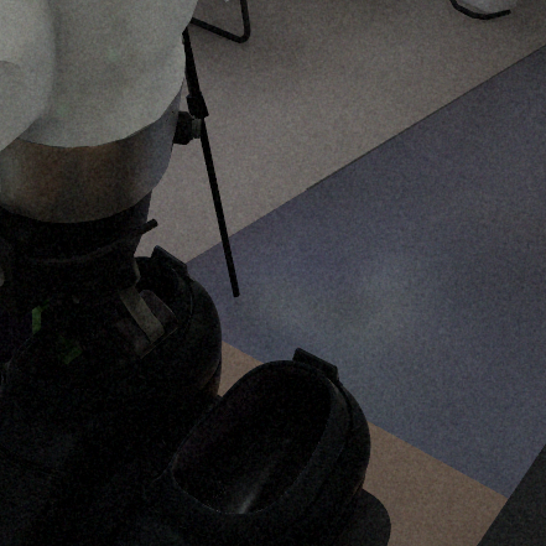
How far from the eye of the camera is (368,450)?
1.731 ft

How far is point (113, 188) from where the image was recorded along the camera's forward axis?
39.0cm

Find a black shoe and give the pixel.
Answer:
(279, 466)

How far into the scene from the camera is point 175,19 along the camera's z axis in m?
0.332

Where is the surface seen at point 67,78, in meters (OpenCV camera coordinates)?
(-0.065, -0.061, 0.328)

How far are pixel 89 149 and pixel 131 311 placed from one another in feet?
0.423

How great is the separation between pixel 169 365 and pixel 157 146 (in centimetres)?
16.9

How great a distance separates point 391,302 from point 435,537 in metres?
1.794

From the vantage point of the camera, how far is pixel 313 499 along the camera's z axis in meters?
0.486

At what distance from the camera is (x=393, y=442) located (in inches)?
31.07

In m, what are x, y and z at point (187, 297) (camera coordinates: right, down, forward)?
(-0.045, 0.013, 0.543)

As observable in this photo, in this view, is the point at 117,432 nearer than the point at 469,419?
Yes

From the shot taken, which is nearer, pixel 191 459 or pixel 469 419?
pixel 191 459

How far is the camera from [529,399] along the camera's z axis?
2.250 meters

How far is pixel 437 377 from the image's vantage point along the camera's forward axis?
227.7 cm

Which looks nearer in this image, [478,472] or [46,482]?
[46,482]

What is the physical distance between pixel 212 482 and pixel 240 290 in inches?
76.09

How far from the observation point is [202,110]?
7.189 ft
